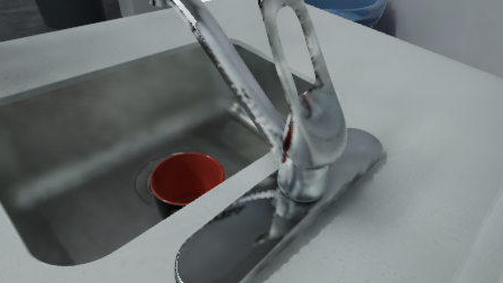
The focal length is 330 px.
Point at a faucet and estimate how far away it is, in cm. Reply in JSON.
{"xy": [223, 265], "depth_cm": 23.4}
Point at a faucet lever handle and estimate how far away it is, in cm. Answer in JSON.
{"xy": [317, 149], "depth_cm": 22.7}
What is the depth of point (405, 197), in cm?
32.2
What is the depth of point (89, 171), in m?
0.495
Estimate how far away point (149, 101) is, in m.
0.536
